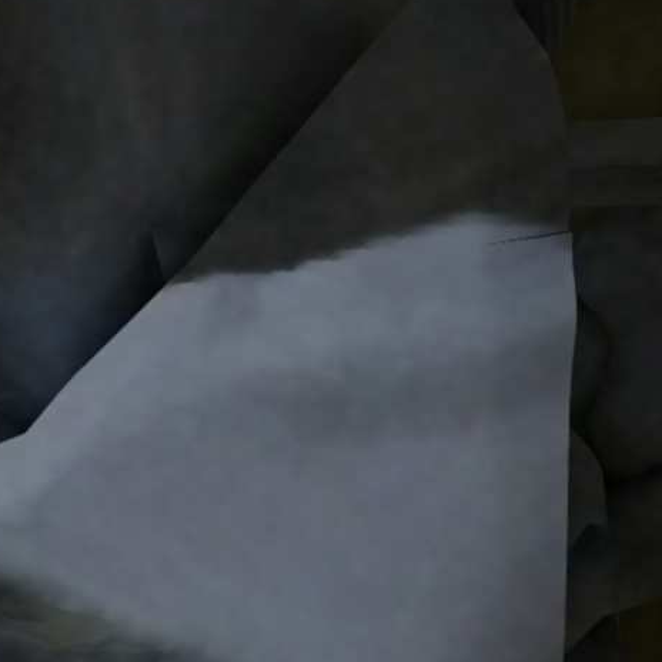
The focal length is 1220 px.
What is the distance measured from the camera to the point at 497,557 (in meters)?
0.10

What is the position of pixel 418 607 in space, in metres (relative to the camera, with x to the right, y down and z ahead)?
(0.007, 0.022, 0.096)

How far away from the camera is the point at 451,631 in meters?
0.10

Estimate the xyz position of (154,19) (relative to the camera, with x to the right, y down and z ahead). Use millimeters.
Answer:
(-14, -25, 100)

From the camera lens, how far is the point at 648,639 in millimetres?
288

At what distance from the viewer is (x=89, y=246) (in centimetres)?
10.7

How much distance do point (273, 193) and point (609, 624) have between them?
17.3 cm

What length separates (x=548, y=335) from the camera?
3.85 inches

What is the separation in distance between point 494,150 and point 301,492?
31mm

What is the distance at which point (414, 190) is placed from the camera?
0.316 feet

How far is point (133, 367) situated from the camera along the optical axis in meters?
0.10

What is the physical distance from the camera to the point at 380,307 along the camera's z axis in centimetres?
9.6

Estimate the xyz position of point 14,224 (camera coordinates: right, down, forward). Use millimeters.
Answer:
(-27, -9, 106)

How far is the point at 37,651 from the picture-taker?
0.11 meters
